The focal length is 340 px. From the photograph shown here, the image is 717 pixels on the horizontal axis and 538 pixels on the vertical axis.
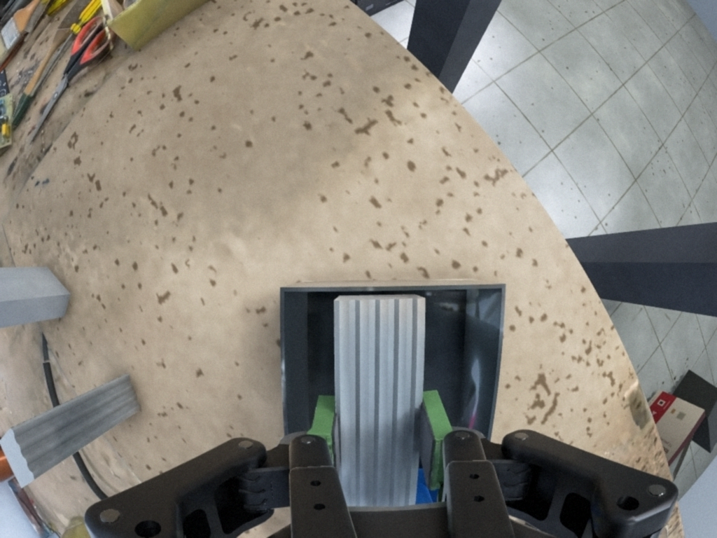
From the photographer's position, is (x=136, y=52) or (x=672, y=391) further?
(x=672, y=391)

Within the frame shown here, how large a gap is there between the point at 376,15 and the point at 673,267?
1.161 m

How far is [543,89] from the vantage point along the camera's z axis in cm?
96.2

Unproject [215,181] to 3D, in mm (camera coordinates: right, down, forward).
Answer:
(-90, -55, 195)

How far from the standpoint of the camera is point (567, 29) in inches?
37.56

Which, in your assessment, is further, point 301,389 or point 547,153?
point 547,153

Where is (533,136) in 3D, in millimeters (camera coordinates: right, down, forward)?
(581, -439, 966)

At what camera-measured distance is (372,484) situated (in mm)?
121

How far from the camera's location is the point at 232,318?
7.73 inches

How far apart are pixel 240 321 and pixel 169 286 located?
0.182 ft

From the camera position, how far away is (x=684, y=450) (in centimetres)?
69.2

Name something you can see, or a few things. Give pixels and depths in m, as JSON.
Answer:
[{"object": "yellow screwdriver", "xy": [89, 14], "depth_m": 0.186}, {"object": "silver heat sink", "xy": [47, 450], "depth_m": 0.105}]

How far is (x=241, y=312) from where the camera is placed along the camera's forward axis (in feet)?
0.644

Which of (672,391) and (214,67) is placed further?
(672,391)

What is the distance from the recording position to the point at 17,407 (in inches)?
7.94

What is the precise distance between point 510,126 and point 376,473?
44.21 inches

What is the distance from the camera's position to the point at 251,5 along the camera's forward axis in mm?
193

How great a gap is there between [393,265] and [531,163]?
3.292ft
